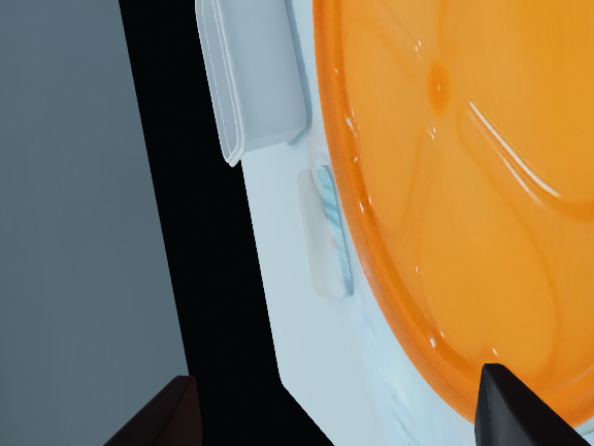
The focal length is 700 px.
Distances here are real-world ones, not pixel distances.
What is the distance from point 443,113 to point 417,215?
4.5 cm

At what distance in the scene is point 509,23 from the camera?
0.554ft

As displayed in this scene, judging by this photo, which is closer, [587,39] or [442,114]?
[587,39]

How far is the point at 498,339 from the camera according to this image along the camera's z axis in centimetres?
20.2

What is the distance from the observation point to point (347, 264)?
0.370 metres

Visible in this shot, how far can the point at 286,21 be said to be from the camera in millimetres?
402

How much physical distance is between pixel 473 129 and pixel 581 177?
0.047m

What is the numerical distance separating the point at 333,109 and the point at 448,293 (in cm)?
10.5

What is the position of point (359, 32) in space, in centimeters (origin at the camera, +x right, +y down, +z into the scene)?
(2.4, -7.2, 26.5)

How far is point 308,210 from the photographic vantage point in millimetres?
398

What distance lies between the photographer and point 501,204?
187mm

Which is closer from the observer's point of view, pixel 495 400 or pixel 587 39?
pixel 495 400

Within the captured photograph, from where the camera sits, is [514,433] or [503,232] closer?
[514,433]

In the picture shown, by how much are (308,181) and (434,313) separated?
0.530ft

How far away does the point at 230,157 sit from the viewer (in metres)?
0.421

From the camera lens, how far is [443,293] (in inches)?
9.16

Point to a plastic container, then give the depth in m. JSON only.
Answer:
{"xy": [264, 59], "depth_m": 0.395}

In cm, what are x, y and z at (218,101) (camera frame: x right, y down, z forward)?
(-5.0, -7.7, 44.9)
